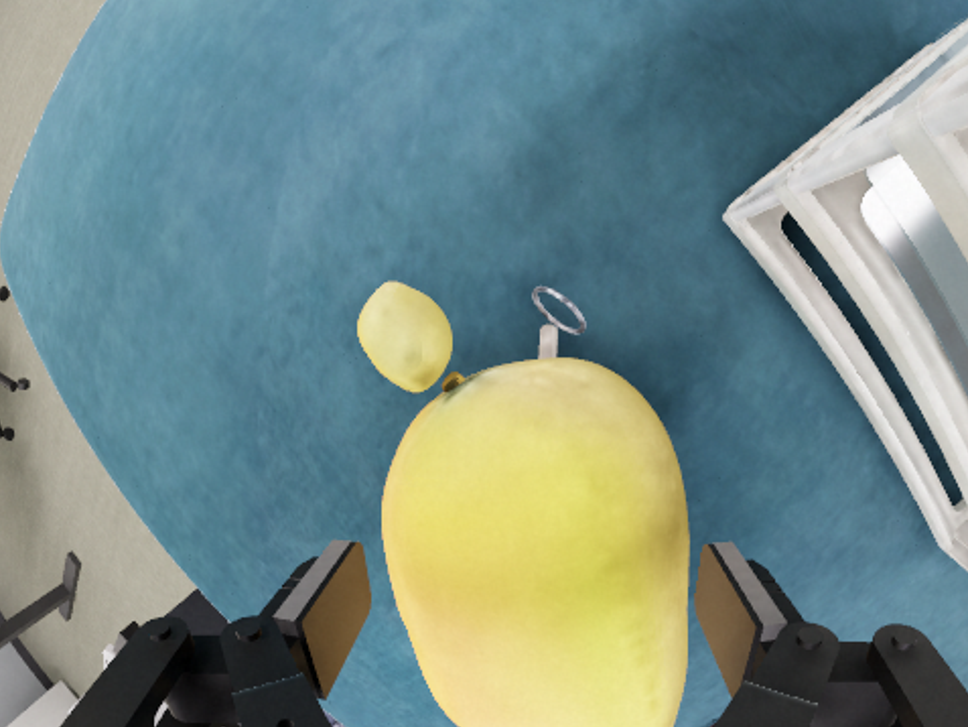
Question: Teleop check — nudging the hand 4 centimeters forward, would it still be short of point x=824, y=443?
Answer: yes

Question: You're trying to reach point x=703, y=244. Move left or right? Reply in plain English.
Answer: right

Question: What translation, sideways and vertical only, points the jaws at point x=824, y=443? Reply in plain English.
Answer: 12.6 centimeters to the right and 0.6 centimeters up should do it.

Question: In the wrist camera, up or down from the end effector centerline, how far is point x=703, y=244? Reply in plain English.
Answer: Shift 8.8 centimeters up to line up.

Question: Tell me the along-axis distance from the gripper's tips to point x=122, y=476. Reply in plain English.
Answer: Close to 12.0 centimeters.

Question: Lateral offset direction of point x=122, y=476 relative to the TCP: left or right? Reply in plain English.
Answer: Left.

